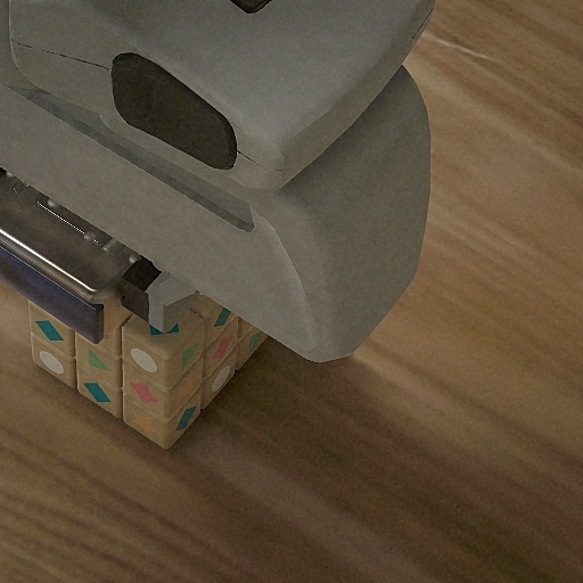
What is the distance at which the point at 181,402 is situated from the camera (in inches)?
25.49

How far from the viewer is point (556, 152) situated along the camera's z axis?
0.74 metres

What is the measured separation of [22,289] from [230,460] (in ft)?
0.37

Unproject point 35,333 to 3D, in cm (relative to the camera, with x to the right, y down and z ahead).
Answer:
(-8.1, 1.3, 66.0)

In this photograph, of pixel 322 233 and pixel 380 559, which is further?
pixel 380 559

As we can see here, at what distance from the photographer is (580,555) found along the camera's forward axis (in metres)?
0.65

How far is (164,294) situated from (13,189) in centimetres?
6.0

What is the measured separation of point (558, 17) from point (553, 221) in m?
0.10

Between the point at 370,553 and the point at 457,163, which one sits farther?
the point at 457,163

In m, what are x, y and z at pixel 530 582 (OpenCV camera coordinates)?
(0.074, 0.090, 0.646)

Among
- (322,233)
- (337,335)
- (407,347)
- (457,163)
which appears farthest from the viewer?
(457,163)

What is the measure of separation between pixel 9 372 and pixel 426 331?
139 millimetres

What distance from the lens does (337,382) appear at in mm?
683

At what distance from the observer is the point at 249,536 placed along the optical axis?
0.65 metres

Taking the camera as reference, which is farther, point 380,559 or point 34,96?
point 380,559

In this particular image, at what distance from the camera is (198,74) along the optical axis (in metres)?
0.43

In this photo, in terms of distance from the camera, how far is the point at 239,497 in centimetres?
65.6

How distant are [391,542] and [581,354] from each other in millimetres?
98

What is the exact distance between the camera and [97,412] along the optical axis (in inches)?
26.40

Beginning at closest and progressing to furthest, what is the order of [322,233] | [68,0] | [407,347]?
[68,0]
[322,233]
[407,347]

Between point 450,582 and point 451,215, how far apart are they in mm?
141

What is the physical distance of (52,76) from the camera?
45.0cm

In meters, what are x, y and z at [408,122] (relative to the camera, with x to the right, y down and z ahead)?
(0.027, -0.039, 0.477)
